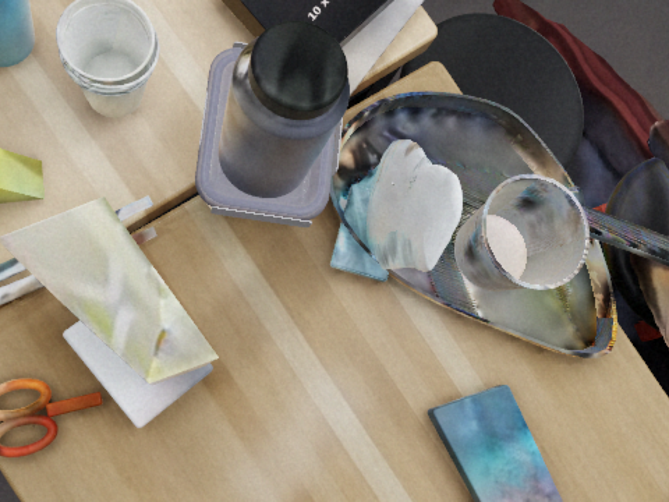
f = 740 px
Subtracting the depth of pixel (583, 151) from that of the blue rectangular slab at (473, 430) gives -16.2 inches.
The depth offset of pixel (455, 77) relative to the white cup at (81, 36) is 14.8 inches.
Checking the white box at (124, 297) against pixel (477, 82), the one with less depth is the white box at (124, 297).
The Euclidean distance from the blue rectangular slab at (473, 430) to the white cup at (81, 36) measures 20.6 inches.
